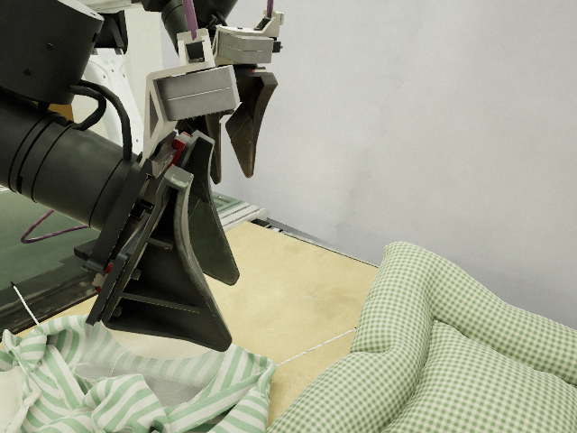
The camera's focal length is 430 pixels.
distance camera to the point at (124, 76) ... 27.7 in
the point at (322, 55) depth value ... 30.7 in
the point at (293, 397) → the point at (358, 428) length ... 4.9 in
